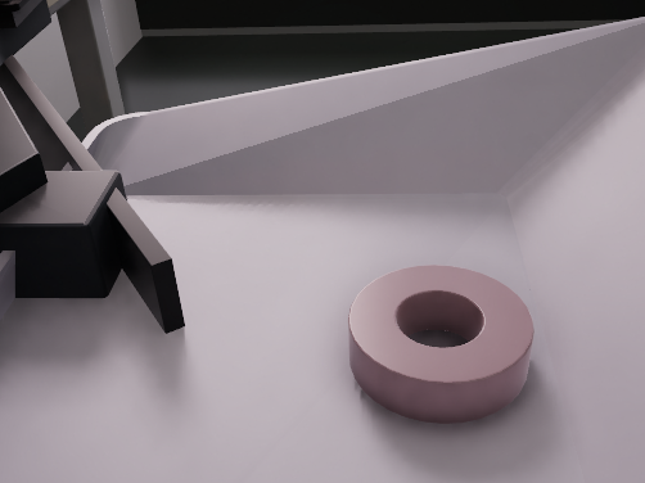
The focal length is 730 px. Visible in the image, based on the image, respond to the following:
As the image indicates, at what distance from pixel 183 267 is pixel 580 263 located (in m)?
0.155

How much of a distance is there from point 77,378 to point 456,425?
128 mm

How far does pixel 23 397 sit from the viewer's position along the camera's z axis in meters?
0.242

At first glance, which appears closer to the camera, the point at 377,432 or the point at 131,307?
the point at 377,432

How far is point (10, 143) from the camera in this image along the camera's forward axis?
29.6 cm

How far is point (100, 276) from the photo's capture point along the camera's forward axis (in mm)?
280

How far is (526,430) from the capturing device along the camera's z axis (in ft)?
0.728

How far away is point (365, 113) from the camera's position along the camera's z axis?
13.46 inches

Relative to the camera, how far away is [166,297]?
0.848 feet

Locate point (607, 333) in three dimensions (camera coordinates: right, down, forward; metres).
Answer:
(0.092, 0.030, 0.238)

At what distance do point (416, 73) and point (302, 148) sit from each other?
6.4 cm

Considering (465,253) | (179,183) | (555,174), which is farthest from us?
(179,183)

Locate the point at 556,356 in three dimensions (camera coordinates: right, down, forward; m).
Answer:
(0.079, 0.039, 0.246)

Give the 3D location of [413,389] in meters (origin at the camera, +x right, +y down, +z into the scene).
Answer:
(0.027, 0.045, 0.220)

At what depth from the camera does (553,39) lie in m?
0.338

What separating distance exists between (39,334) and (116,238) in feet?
0.156

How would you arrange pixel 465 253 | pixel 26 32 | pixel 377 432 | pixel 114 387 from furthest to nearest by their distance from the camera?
pixel 26 32
pixel 465 253
pixel 114 387
pixel 377 432

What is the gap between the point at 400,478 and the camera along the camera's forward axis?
8.24 inches

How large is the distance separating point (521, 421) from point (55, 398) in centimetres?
15.1

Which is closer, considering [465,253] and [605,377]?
[605,377]

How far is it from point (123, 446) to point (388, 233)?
0.145m

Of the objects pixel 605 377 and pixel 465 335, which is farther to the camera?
pixel 465 335

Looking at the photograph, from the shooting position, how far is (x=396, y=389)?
0.223 meters
